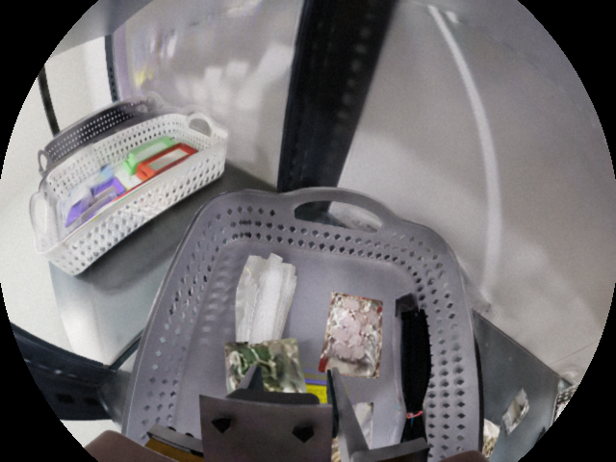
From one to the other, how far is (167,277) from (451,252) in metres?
0.262

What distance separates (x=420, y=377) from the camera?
153 millimetres

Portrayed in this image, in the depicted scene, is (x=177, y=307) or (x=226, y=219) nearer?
(x=177, y=307)

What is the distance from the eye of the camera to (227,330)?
0.176 meters

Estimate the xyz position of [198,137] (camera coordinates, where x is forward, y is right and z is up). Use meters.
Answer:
(0.348, -0.209, 0.180)

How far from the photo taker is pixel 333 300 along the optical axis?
214mm

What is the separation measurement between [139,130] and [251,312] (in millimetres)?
445

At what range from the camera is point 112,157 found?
297 mm

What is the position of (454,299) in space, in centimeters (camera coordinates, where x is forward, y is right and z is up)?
(17.3, 14.7, -6.9)

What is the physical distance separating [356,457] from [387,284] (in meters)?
0.214

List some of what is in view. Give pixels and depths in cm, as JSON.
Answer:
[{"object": "white basket", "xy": [71, 259], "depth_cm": 14.1}, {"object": "green box", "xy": [156, 149], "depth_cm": 32.5}, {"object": "packet", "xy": [84, 193], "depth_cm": 22.1}, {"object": "grey basket", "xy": [204, 370], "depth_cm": 14.7}]

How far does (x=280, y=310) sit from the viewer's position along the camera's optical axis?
0.631 ft

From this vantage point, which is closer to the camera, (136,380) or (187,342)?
(136,380)

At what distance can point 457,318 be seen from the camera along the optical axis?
161 mm

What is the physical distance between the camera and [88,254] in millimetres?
164

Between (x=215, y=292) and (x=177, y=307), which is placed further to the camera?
(x=215, y=292)

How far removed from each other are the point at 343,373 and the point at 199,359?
131 mm

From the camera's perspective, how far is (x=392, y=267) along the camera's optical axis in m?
0.257
